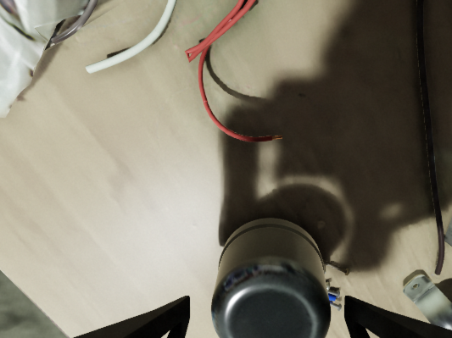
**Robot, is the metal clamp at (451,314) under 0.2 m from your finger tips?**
Yes.

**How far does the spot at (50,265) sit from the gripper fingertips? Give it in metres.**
0.162

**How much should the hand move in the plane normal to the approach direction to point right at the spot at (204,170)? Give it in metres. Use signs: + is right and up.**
(-0.041, 0.079)

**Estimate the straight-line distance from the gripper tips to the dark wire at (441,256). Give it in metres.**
0.128

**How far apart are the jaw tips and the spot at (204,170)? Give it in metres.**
0.092

